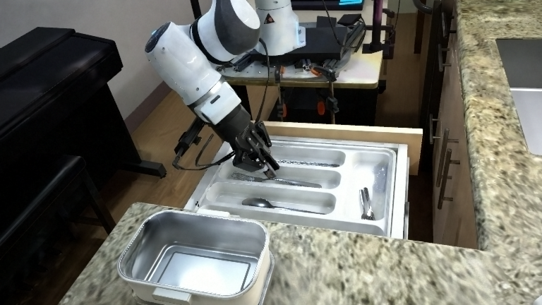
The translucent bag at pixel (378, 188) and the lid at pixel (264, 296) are 15 inches apart.
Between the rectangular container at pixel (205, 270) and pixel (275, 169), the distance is 13 inches.
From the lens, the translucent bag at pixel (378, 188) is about 32 inches away.
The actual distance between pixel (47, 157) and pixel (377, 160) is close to 50 inches.
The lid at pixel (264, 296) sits 20 inches from the camera.
